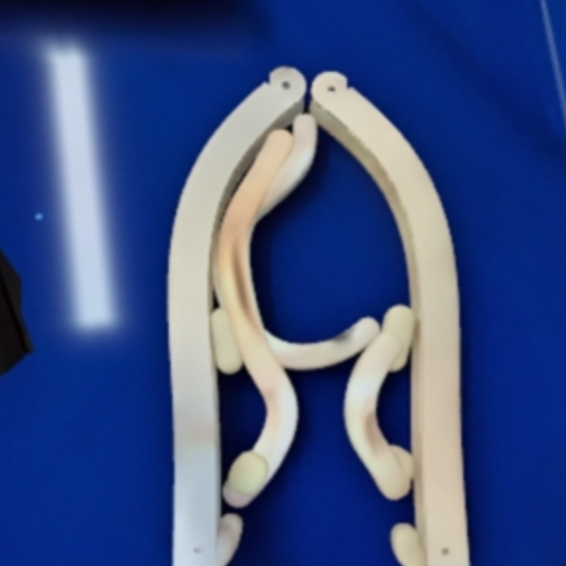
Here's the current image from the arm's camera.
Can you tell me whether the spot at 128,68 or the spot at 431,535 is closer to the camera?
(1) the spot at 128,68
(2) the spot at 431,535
2
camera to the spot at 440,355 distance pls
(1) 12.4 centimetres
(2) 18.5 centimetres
1
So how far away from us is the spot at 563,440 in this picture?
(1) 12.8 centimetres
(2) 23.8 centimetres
1
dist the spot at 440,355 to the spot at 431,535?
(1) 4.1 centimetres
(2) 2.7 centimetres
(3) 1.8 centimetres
1
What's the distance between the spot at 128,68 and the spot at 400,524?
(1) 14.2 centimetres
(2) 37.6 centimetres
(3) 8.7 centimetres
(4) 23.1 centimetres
1
